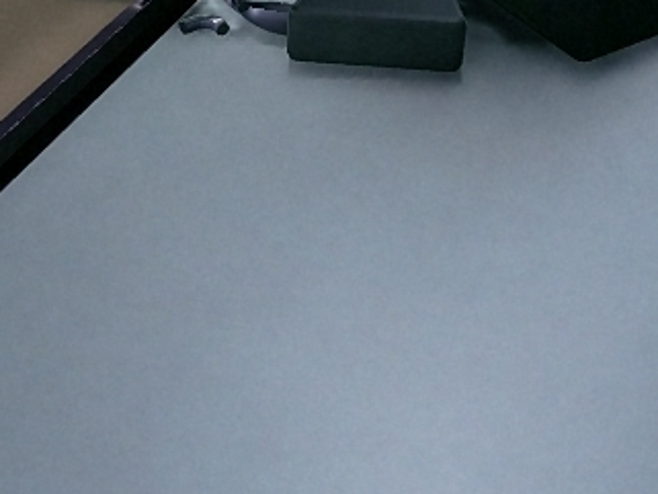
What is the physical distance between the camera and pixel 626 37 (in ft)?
2.220

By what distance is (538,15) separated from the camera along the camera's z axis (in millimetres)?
683

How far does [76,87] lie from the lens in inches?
25.33

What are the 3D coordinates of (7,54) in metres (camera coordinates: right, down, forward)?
(-0.141, -0.085, 0.642)

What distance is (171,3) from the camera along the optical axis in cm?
70.2

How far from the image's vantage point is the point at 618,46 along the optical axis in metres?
0.677

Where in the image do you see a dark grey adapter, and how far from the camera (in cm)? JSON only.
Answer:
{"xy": [392, 9], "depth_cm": 64.9}

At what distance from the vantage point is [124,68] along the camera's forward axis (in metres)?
0.675

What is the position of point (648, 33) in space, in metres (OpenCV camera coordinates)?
(0.152, -0.101, 0.685)

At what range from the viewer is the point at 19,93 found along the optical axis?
24.41 inches

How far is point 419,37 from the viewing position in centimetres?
65.0

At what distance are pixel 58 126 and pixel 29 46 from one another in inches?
1.55
